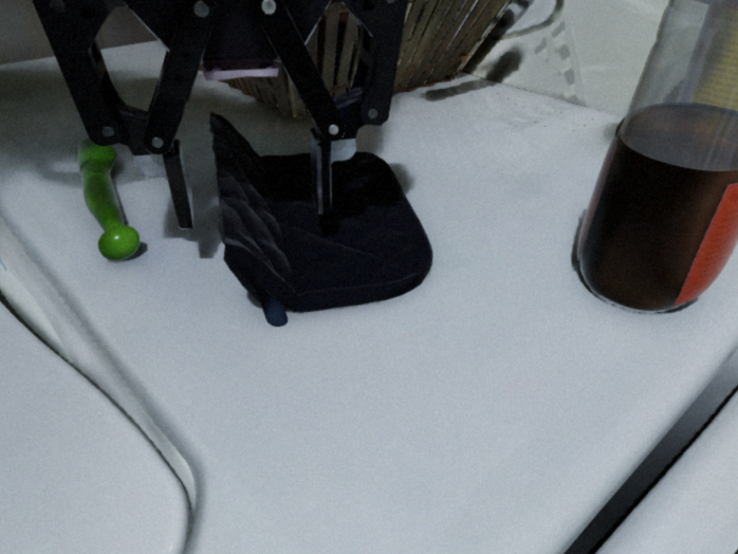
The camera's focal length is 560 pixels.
Tell me the distance between the camera and the green plastic utensil at x=114, y=235. I need it in inches. Digits only.
11.0

Tell me the distance between the camera and point x=113, y=197. I need it in inches. Digits only.
12.8

Tell me the distance between the camera and point x=245, y=519. I need it in inches. Digits only.
7.0

Tell me the distance between the camera and the black quilted cloth at x=380, y=256. I need it in inches. Digits only.
11.2

Tell me the distance between the camera and the basket at x=422, y=69. I need it in inches. Digits only.
20.2

